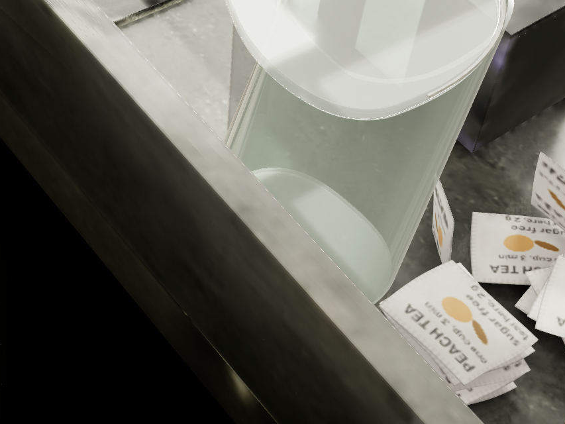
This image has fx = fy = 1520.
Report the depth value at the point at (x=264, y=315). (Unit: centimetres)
around 66.6 centimetres
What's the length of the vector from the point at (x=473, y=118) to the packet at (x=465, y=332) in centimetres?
around 15.0 centimetres
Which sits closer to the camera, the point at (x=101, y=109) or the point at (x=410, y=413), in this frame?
the point at (x=410, y=413)
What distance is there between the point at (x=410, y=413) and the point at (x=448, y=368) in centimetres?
around 9.8 centimetres
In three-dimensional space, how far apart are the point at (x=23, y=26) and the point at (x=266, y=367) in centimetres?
around 21.1 centimetres
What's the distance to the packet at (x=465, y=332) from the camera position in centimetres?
around 70.5 centimetres
